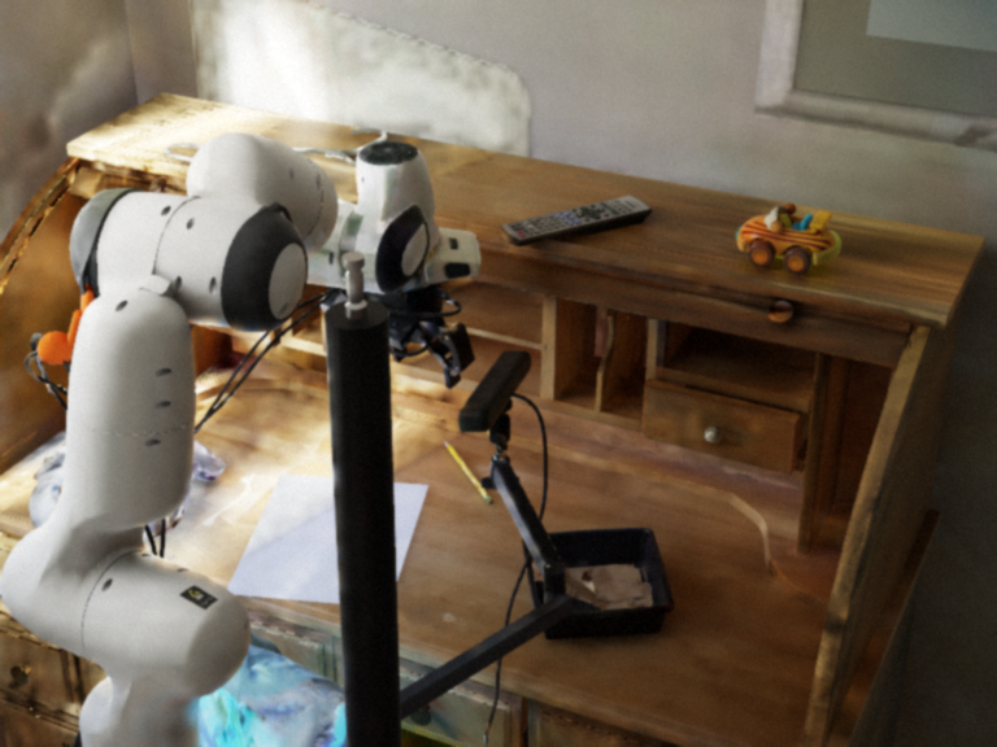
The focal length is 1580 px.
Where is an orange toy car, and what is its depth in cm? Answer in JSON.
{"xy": [792, 245], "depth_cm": 186.5}
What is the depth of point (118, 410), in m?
1.33
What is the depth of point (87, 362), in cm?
133.1
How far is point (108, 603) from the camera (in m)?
1.39
